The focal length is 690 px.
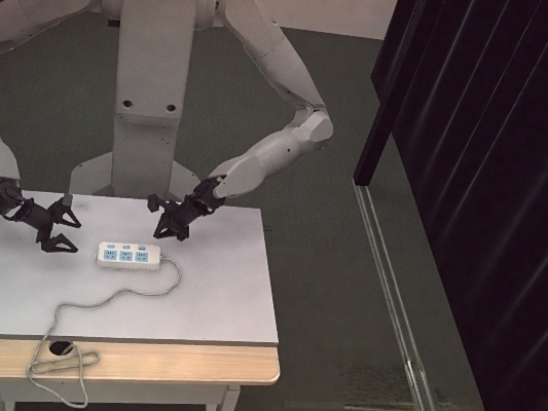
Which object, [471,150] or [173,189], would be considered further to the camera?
[471,150]

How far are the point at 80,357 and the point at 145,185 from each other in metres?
0.684

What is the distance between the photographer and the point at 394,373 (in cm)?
265.5

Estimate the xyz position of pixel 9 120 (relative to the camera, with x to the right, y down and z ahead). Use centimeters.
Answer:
(-123.8, -39.8, 323.2)

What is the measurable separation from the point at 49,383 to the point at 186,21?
1.073m

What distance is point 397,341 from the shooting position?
2.770 meters

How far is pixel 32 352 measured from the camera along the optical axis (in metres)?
1.675

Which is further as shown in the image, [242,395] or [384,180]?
[384,180]

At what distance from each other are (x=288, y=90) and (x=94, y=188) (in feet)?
2.834

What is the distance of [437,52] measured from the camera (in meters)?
3.299

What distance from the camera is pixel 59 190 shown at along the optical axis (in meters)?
2.976

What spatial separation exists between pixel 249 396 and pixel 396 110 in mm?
1401

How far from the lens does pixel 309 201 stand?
3260 mm

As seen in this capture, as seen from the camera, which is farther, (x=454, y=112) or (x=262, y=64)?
(x=454, y=112)

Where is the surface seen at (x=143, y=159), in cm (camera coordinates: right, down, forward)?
(-40.1, -14.0, 212.3)

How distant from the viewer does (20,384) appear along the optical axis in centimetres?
193.8

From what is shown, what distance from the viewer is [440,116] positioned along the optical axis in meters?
3.205
